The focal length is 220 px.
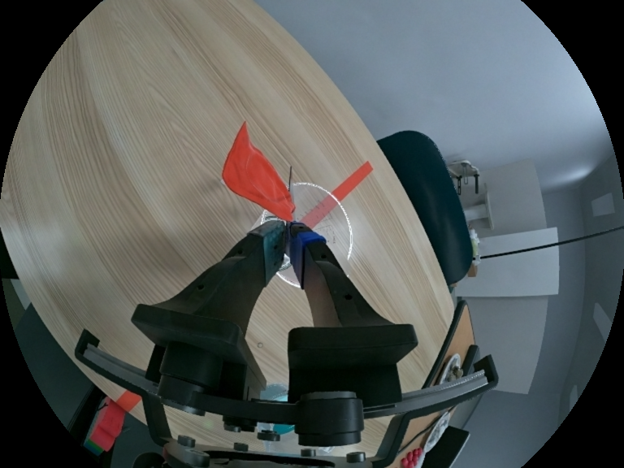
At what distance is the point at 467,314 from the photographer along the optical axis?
61.0 cm

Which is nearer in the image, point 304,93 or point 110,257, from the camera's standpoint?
point 110,257

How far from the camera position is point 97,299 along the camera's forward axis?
0.451 ft

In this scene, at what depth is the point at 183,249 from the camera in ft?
0.660

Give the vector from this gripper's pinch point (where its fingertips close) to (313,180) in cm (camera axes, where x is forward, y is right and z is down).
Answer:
(18.2, 1.5, -6.9)

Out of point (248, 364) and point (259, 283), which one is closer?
point (248, 364)

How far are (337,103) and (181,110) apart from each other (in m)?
0.278

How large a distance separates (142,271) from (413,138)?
0.528 m

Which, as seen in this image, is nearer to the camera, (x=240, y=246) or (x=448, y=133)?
(x=240, y=246)

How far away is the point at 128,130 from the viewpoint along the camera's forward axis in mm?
169

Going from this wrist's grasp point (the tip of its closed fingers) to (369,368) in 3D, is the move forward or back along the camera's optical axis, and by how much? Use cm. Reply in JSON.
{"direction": "back", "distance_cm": 7.3}

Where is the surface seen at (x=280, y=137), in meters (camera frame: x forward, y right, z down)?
(0.283, -0.044, -0.136)

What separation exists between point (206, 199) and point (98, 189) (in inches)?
5.29

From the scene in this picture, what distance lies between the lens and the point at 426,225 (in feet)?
1.713

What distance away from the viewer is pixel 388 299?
1.197ft

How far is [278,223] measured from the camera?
0.327 feet

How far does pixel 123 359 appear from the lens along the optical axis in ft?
0.461

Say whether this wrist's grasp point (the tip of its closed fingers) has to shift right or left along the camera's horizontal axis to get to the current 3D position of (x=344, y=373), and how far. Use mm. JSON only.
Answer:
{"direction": "right", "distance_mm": 21}

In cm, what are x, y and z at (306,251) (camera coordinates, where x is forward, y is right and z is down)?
(8.8, -0.2, 0.7)

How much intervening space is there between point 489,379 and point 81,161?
1.210ft

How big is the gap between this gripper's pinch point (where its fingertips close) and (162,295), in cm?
17.0

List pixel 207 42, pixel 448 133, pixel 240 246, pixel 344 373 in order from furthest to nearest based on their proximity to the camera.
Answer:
1. pixel 448 133
2. pixel 207 42
3. pixel 240 246
4. pixel 344 373

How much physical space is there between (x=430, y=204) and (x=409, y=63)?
2.244 ft

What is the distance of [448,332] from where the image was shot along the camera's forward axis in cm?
53.2

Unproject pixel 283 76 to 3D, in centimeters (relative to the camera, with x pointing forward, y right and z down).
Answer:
(29.9, -4.8, -26.8)

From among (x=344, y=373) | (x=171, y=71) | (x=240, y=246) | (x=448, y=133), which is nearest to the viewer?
(x=344, y=373)

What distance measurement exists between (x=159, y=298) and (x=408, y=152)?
0.523m
